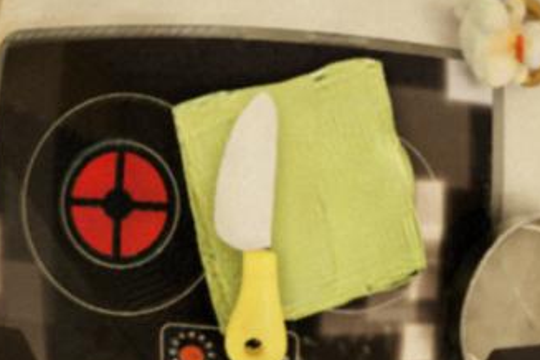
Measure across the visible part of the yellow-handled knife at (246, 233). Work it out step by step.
True span: about 2.3 cm
Edge pixels: (218, 235), (270, 233)
Span in the image = sqrt((270 - 218)^2 + (235 - 233)^2) = 52 px
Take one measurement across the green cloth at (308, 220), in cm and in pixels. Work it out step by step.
True span: about 10.7 cm
Edge pixels: (274, 84), (330, 308)
Span in the image = sqrt((330 - 274)^2 + (308 - 84)^2) = 231 px
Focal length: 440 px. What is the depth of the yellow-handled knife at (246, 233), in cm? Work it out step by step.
Depth = focal length * true span / span in the image = 440 * 2.3 / 52 = 19.5 cm
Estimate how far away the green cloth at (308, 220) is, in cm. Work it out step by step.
Depth = focal length * true span / span in the image = 440 * 10.7 / 231 = 20.4 cm
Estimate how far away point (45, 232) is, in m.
0.20
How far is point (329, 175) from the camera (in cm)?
20.0
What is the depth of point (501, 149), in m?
0.21
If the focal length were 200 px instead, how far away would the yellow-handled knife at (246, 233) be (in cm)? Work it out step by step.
Depth = focal length * true span / span in the image = 200 * 2.3 / 52 = 8.8 cm
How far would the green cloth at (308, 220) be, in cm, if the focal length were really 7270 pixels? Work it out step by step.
Depth = focal length * true span / span in the image = 7270 * 10.7 / 231 = 336.7 cm
